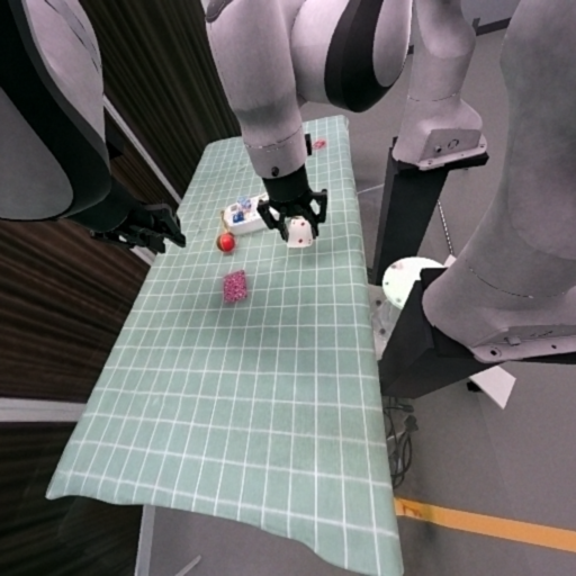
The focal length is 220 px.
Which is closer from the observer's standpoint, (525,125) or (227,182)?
(525,125)

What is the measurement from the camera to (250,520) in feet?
1.07

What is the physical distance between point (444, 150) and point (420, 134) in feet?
0.28

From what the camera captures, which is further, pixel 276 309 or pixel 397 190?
pixel 397 190

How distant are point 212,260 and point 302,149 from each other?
405 mm

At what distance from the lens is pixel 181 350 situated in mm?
500

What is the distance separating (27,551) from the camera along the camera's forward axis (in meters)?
0.47

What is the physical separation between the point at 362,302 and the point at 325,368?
156 millimetres

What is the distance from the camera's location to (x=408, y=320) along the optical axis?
510 millimetres

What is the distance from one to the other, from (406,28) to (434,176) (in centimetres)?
50.5

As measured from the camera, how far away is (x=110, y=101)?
823 millimetres

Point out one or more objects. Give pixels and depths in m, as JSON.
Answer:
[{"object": "playing card", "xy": [232, 284], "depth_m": 0.558}]

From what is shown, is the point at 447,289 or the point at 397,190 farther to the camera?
the point at 397,190

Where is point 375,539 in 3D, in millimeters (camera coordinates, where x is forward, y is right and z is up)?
(287, 113, -325)

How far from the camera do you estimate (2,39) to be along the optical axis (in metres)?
0.09

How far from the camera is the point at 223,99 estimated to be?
92.8 centimetres

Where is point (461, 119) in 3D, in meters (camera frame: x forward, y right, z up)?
(0.527, 0.412, 0.399)

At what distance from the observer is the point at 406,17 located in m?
0.22
